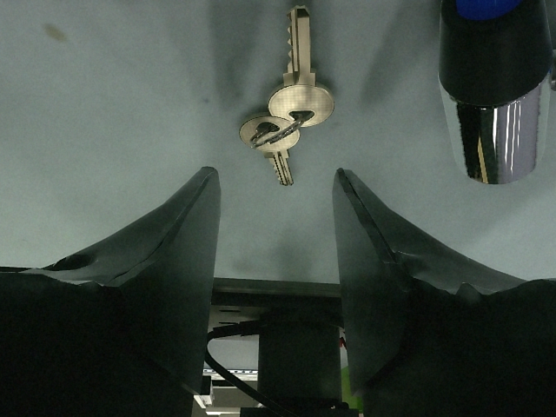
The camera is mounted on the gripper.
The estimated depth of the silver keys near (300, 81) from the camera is 130 mm.
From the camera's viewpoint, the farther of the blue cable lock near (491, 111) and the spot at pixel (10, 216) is the spot at pixel (10, 216).
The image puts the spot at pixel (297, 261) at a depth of 272 mm.
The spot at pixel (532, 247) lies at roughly 245 mm from the camera.
